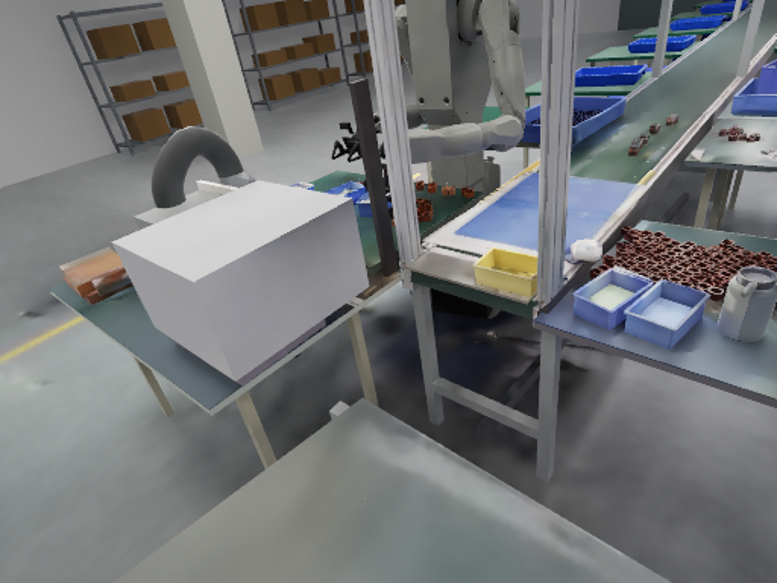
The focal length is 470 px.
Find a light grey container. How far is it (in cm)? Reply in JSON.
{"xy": [756, 287], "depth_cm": 90.7}
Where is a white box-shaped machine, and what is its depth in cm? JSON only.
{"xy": [263, 245], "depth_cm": 96.3}
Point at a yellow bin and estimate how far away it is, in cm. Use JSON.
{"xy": [513, 271], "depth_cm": 125.5}
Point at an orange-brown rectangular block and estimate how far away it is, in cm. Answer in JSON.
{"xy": [91, 280], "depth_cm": 150.7}
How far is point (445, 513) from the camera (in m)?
0.744
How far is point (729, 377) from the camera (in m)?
0.894
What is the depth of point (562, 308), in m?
1.147
